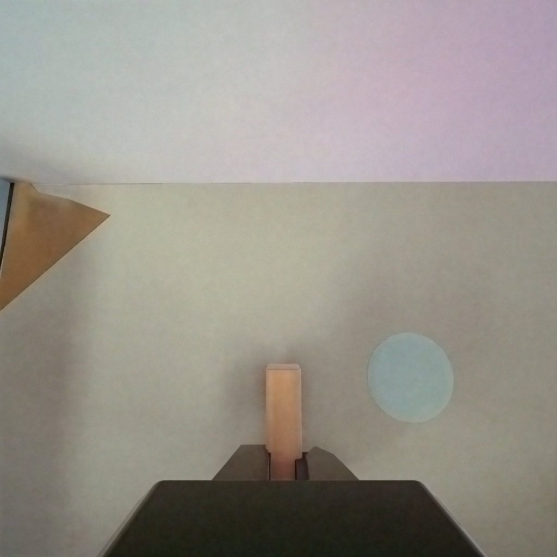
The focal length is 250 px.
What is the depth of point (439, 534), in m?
0.018
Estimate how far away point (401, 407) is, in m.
0.098
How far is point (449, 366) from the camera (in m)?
0.100
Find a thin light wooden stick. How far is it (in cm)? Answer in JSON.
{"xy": [285, 377], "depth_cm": 7.6}
